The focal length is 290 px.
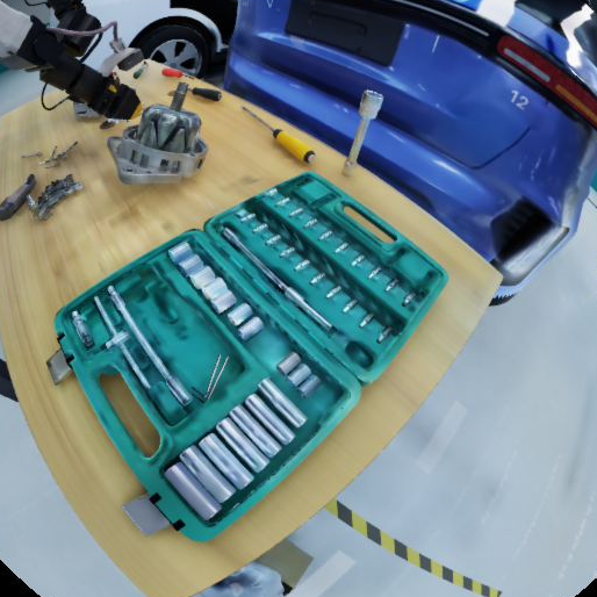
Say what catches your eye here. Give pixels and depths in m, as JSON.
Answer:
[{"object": "rectifier plate", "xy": [58, 193], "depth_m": 0.323}, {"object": "grey alternator component", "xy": [156, 152], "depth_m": 0.304}, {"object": "deep socket", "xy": [267, 445], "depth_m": 0.206}]

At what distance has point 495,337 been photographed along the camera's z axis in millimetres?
1241

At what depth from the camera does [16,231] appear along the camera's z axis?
0.288m

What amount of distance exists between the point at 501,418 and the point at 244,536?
1308 mm

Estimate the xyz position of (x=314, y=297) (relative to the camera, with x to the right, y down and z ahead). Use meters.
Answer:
(0.016, -0.001, 0.290)

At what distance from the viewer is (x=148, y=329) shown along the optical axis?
256 millimetres

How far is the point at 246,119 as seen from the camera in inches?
20.34

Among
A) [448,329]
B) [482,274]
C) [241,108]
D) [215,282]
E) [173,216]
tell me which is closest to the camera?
[215,282]

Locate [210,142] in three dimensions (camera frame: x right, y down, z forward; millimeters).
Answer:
(-160, -275, 452)

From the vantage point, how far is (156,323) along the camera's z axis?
26.1cm

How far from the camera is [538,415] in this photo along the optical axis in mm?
1034

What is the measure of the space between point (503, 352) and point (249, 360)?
145.1cm

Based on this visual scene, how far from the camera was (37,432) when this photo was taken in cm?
18.5

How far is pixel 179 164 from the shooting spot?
1.097 feet

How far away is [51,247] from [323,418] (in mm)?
392

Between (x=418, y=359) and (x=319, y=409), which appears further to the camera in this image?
(x=418, y=359)

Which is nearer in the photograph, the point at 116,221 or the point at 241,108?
the point at 116,221

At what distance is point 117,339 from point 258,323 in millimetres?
133
